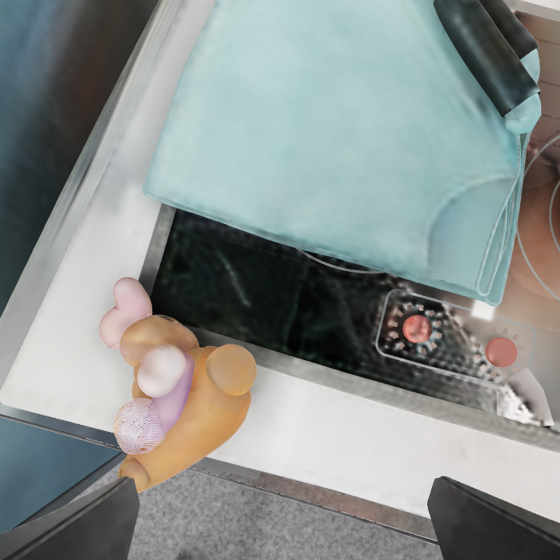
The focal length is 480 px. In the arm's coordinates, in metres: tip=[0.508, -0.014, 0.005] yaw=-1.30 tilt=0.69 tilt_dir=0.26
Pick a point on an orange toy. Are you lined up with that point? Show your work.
Orange toy: pixel (190, 411)
Going straight down, the gripper lands at: (274, 432)
Error right in the image ~ -0.031 m
Error up in the image ~ 0.014 m
Image right, in the arm's axes = (cos(yaw), sin(yaw)) = (cos(-1.30), sin(-1.30)) = (0.267, -0.964)
Image up, in the arm's axes = (-sin(yaw), cos(yaw)) = (0.964, 0.267)
Move = error right * image right + error up * image up = -0.031 * (0.267, -0.964) + 0.014 * (0.964, 0.267) = (0.005, 0.034) m
Target = tip + move = (0.508, -0.014) + (0.005, 0.034) = (0.513, 0.020) m
Distance to move = sqrt(0.005**2 + 0.034**2) = 0.034 m
Lined up (within 0.02 m)? 0.034 >= 0.02, so no
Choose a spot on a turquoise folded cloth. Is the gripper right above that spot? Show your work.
Turquoise folded cloth: pixel (410, 138)
Going straight down, the gripper lands at: (274, 432)
Error right in the image ~ 0.056 m
Error up in the image ~ 0.123 m
Image right, in the arm's axes = (cos(yaw), sin(yaw)) = (cos(-1.30), sin(-1.30)) = (0.267, -0.964)
Image up, in the arm's axes = (-sin(yaw), cos(yaw)) = (0.964, 0.267)
Move = error right * image right + error up * image up = 0.056 * (0.267, -0.964) + 0.123 * (0.964, 0.267) = (0.134, -0.021) m
Target = tip + move = (0.508, -0.014) + (0.134, -0.021) = (0.642, -0.035) m
Distance to move = sqrt(0.134**2 + (-0.021)**2) = 0.136 m
Lined up (within 0.02 m)? 0.136 >= 0.02, so no
